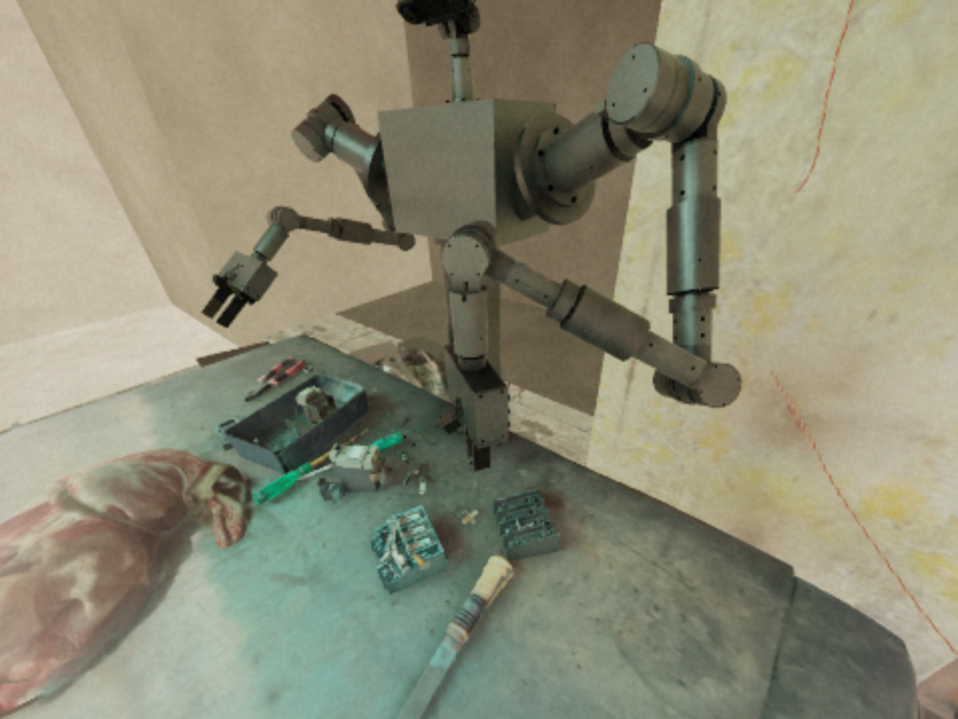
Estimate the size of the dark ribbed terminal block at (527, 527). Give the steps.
Real span ≈ 9.1 cm
Edges: (518, 494), (535, 555)
Apparent span = √((535 − 518)² + (555 − 494)²) = 63 px
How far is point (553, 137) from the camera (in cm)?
60.9
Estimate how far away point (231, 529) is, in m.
0.552
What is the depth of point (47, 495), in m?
0.568
